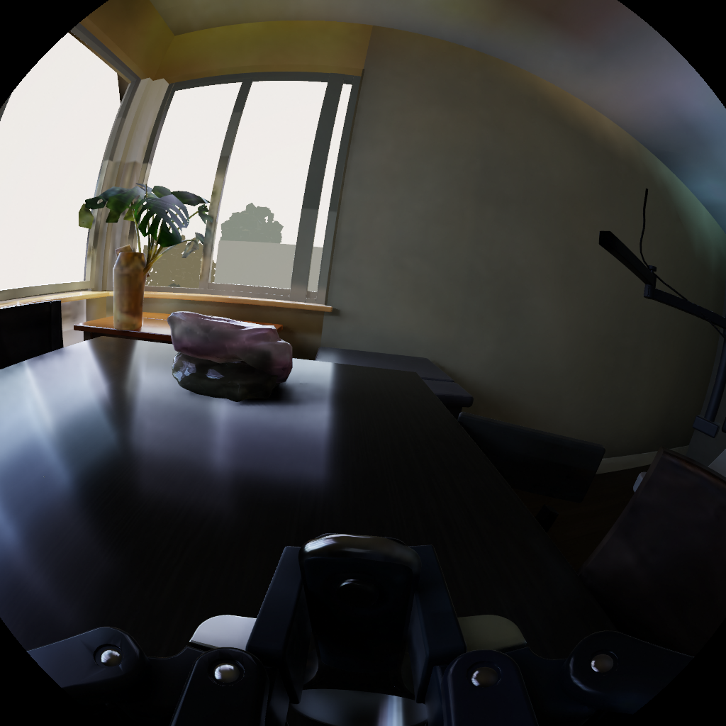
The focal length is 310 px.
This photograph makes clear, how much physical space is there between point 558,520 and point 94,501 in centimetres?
177.7

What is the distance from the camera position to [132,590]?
0.112m

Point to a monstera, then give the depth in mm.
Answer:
(136, 269), 738 mm

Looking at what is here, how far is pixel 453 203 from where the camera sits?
118.4 centimetres

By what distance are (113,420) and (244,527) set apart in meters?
0.251

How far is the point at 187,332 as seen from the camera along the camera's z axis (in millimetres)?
399

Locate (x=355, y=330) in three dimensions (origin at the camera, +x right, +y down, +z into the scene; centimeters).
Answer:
(-3.2, -14.0, 129.4)

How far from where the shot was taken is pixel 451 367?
53.96 inches

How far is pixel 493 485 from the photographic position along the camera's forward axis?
0.298 m

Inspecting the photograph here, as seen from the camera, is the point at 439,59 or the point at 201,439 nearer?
the point at 201,439

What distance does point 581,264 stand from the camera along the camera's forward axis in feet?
4.237

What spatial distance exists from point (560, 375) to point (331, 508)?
5.359 ft

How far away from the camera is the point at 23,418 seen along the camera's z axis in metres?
0.215

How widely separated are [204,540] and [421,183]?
4.549ft

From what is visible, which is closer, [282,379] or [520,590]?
[520,590]

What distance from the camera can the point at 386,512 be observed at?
0.802 ft

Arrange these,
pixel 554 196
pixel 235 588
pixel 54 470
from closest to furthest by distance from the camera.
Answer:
pixel 235 588 → pixel 54 470 → pixel 554 196

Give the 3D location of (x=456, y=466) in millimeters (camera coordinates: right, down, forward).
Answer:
(110, 122, 333)
